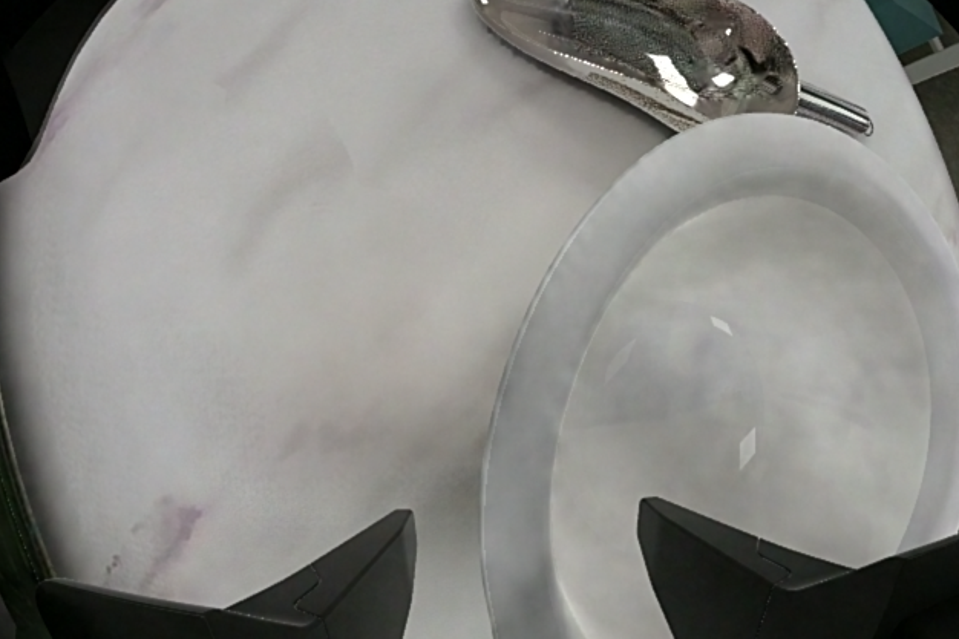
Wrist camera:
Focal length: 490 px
If I'm the end effector, what's the offset to the silver metal scoop from my fingertips? Tell me briefly.
=> Shift 4.0 inches right, 7.2 inches up and 6.7 inches forward.
How far left/right must the TCP travel to sit in line with pixel (406, 442)? Tell me briefly.
=> 1.9 inches left, more or less.
Is pixel (791, 236) within 2 inches of the gripper's line of approach?
=> no
Guess how far pixel (884, 101) is from the lens. Tell me briefly.
=> Approximately 10.3 inches.
What's the left-right separation from the fingertips to pixel (884, 101)? Tell me briefly.
=> Estimate: 12.7 inches right.
